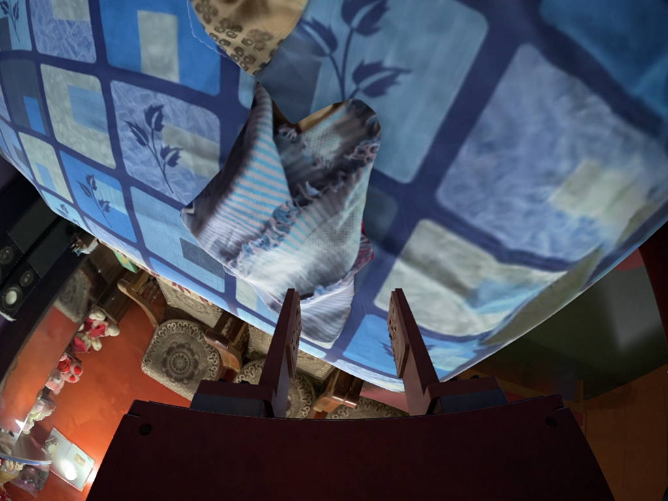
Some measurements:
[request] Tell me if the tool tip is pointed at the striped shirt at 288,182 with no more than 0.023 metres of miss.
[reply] no
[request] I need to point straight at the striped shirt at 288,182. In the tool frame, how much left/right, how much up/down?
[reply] 0.051 metres left and 0.017 metres up
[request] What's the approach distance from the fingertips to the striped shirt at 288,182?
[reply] 0.179 metres
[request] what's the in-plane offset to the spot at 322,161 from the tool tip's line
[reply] 0.017 metres left and 0.036 metres up
